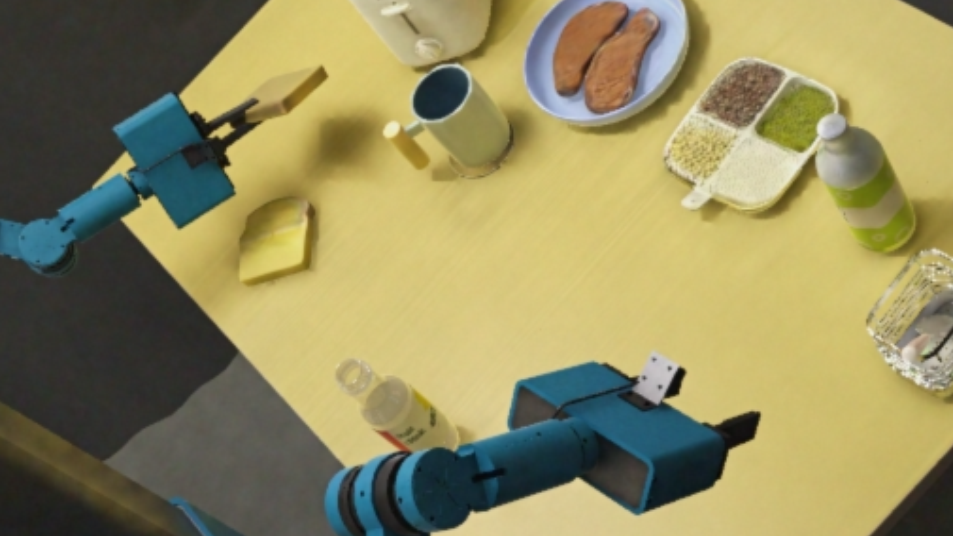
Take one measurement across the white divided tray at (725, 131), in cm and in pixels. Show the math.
Actual size ≈ 19.5 cm
Opposite edges: (694, 211), (796, 71)
Size in pixels = √((796 - 694)² + (211 - 71)²) = 173 px
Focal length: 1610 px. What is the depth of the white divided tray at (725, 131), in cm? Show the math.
Depth = focal length · actual size / size in pixels = 1610 · 19.5 / 173 = 181.5 cm
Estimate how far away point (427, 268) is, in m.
1.914
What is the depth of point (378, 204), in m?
1.999
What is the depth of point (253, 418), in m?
2.931
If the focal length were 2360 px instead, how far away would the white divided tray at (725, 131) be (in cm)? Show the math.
Depth = focal length · actual size / size in pixels = 2360 · 19.5 / 173 = 266.0 cm
